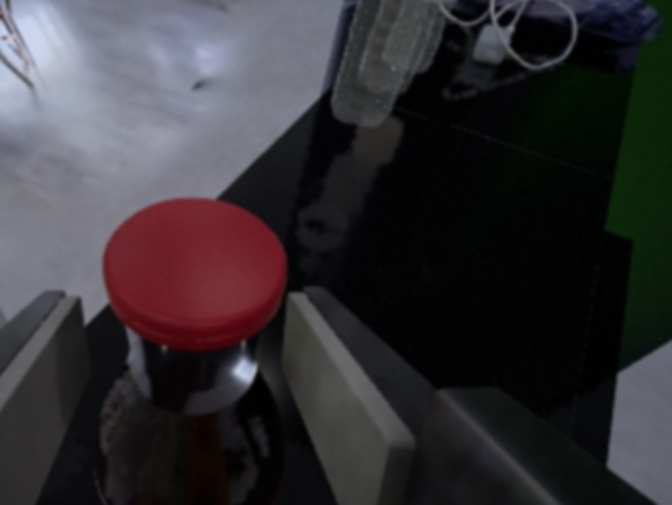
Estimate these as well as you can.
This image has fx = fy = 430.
### what's the real distance pixel 460,285 to pixel 268,458
Answer in millimeters. Format: JSON
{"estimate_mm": 314}

### what's the real distance the purple plastic packaging near 638,19 to pixel 523,356
Answer in millimeters. Format: JSON
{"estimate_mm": 687}

### what's the real distance pixel 534,88 to pixel 385,127
Answer in millimeters. Format: JSON
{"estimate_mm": 238}

### what's the real distance pixel 297,377 to pixel 27,330
Answer in millimeters. Format: JSON
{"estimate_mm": 47}

### If I'm looking through this camera, how far away is the purple plastic packaging near 638,19? Answer in millimeters. Format: JSON
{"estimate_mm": 850}

### Give me the depth of pixel 27,330. Answer in millimeters. Format: JSON
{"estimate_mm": 54}

